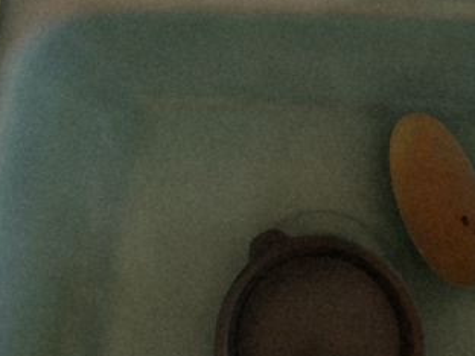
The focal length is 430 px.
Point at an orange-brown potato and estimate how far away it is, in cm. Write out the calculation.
Pixel: (462, 230)
Endpoints: (406, 115), (474, 285)
Size in the image = √((474 − 406)² + (285 − 115)²) = 183 px
Actual size ≈ 6.5 cm
Distance = focal length × actual size ÷ size in the image = 430 × 6.5 ÷ 183 = 15.3 cm
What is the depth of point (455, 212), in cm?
14.8
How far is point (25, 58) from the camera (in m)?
0.140
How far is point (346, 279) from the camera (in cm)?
14.6
